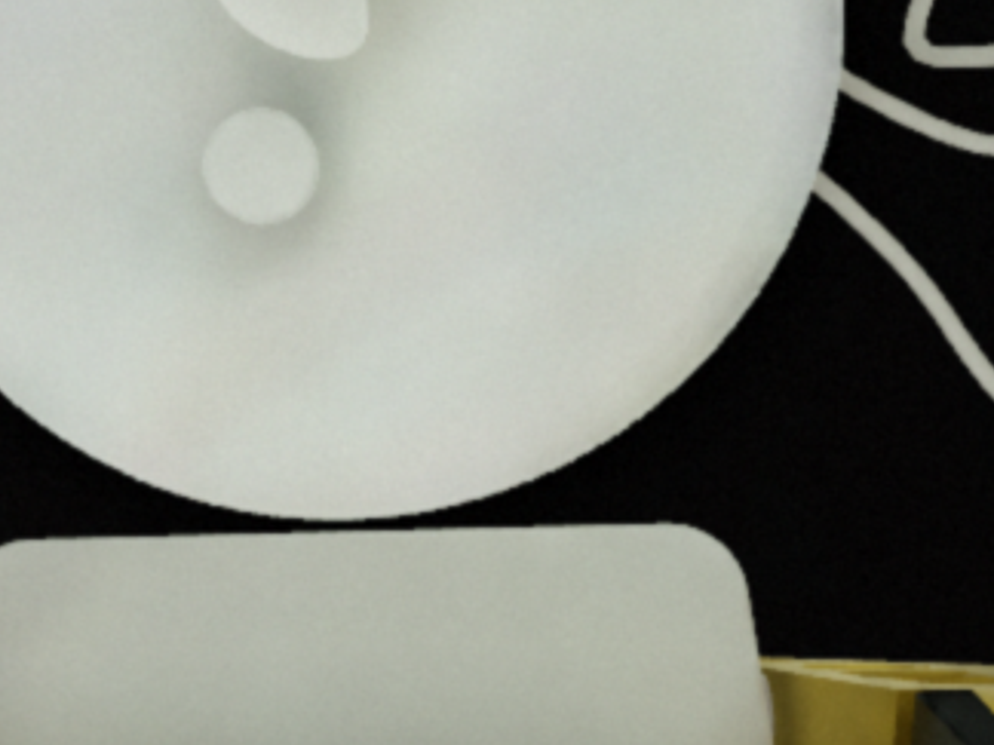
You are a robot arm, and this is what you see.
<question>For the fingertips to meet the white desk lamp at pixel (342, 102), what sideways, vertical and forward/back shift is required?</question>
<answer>0.3cm to the right, then 5.7cm up, then 9.2cm forward</answer>
